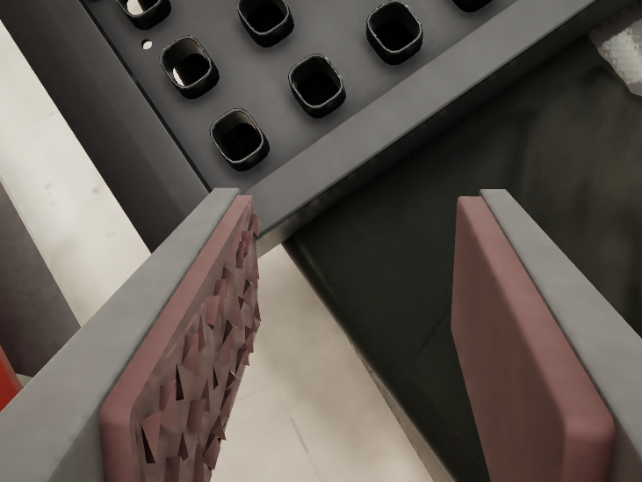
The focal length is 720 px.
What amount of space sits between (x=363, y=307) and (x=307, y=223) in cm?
2.2

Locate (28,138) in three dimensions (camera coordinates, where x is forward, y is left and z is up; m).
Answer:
(0.632, 0.256, 0.090)

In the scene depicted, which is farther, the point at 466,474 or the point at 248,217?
the point at 466,474

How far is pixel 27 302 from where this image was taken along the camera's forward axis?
48.3 centimetres

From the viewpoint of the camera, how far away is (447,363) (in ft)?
0.50

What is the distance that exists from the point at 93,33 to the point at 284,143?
46 millimetres

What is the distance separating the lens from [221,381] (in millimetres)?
75

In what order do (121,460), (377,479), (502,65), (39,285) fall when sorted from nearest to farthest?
(121,460), (502,65), (39,285), (377,479)

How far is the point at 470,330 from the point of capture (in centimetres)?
8.2

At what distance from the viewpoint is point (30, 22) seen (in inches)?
6.07

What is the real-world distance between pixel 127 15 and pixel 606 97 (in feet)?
0.34

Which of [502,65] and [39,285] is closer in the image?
[502,65]

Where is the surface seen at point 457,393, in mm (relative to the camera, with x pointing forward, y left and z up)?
(150, -28, -32)

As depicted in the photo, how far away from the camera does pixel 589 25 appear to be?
0.16 m

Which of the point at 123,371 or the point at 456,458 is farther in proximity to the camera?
the point at 456,458

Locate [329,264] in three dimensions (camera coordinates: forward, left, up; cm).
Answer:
(15.5, -0.2, -0.5)

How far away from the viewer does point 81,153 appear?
62.8 centimetres

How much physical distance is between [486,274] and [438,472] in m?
0.49

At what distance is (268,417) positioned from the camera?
0.58 meters

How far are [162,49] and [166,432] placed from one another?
118mm

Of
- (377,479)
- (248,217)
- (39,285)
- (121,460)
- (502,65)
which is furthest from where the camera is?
(377,479)

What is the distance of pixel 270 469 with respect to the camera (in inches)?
22.72

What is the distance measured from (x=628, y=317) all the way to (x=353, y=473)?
18.01 inches
